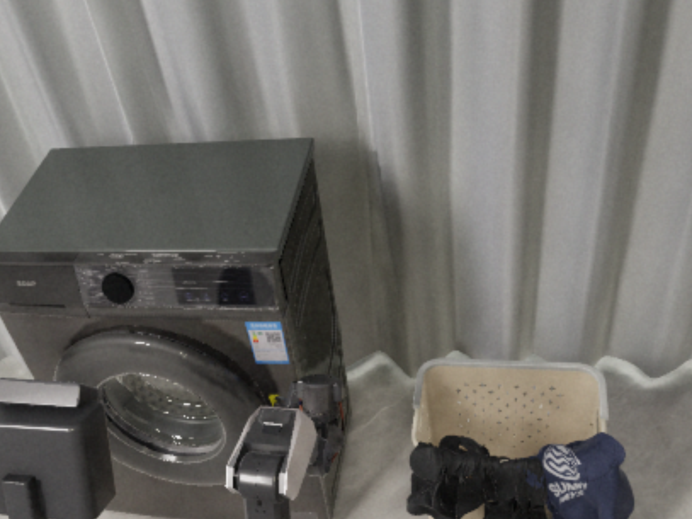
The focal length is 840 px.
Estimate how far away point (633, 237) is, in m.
1.94
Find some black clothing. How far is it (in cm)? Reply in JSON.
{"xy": [446, 484], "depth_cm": 171.1}
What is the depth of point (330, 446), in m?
1.28
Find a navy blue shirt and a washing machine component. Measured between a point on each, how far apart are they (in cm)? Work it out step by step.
Navy blue shirt: pixel (599, 489), depth ~ 162.1 cm
Washing machine component: pixel (33, 271), depth ~ 156.9 cm
Difference across the image ~ 115.8 cm
Depth difference = 162.1 - 156.9 = 5.2 cm
Distance = sqrt(difference across the image**2 + depth difference**2) = sqrt(115.8**2 + 5.2**2) = 115.9 cm
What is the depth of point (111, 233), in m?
1.58
